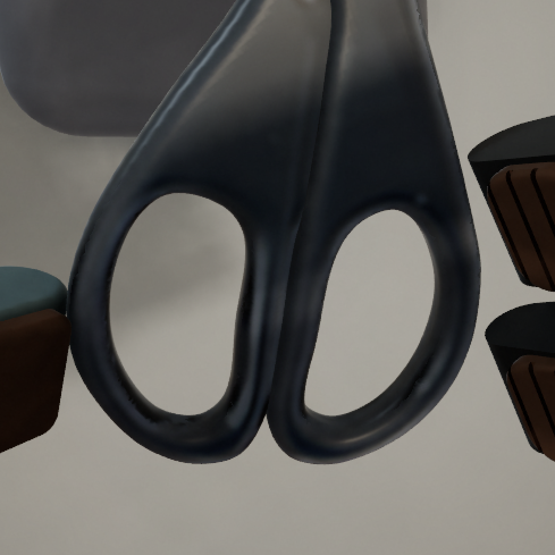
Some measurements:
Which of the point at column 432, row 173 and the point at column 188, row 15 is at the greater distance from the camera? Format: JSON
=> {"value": "point at column 188, row 15"}
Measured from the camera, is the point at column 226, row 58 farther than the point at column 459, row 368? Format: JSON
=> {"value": false}
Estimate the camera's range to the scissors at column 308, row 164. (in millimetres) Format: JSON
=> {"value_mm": 109}
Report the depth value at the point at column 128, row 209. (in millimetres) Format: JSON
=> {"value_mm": 107}
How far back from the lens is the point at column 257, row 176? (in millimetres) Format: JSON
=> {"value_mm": 108}
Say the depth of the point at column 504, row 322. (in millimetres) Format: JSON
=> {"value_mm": 122}
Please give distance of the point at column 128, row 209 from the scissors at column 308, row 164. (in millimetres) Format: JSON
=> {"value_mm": 24}
